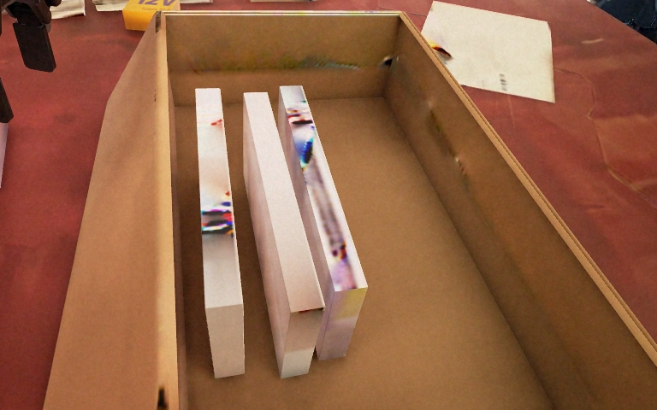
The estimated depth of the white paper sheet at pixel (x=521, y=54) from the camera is 71.7 cm.
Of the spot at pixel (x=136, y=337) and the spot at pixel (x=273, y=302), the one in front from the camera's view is the spot at pixel (x=136, y=337).
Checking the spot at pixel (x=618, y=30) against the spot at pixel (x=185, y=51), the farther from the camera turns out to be the spot at pixel (x=618, y=30).
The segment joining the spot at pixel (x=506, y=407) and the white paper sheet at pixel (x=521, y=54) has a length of 57.4 cm.
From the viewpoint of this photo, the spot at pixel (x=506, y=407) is 33.1 cm away.
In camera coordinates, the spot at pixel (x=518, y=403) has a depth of 33.4 cm.
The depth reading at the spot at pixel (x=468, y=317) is 37.9 cm.
